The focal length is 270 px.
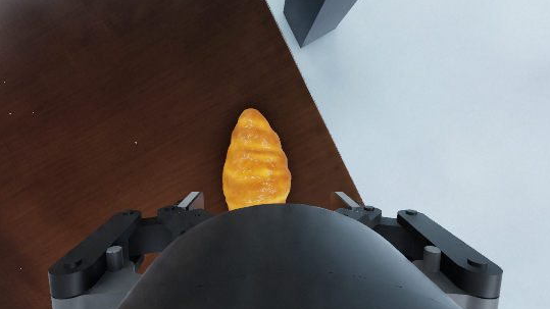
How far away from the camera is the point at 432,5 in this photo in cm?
101.2

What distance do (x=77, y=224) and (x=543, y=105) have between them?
4.853ft

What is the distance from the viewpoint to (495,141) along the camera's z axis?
108.7 centimetres

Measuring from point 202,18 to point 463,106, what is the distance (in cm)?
110.9

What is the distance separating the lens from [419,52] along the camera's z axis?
1.032 meters

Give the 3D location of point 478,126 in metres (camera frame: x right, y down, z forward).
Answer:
(0.769, -0.102, 1.077)

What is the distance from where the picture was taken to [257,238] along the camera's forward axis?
0.041 m

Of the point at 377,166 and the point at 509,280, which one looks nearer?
the point at 377,166

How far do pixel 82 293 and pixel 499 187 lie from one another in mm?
1402

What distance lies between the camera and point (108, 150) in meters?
0.293

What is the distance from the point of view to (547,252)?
1158mm

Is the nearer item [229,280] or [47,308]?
[229,280]

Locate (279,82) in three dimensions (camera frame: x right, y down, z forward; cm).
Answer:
(0.3, -7.6, 29.0)

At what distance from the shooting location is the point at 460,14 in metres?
1.020

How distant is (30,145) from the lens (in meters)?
0.288

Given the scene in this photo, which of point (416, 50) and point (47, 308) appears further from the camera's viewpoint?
point (416, 50)

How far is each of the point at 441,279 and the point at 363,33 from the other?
3.529 feet

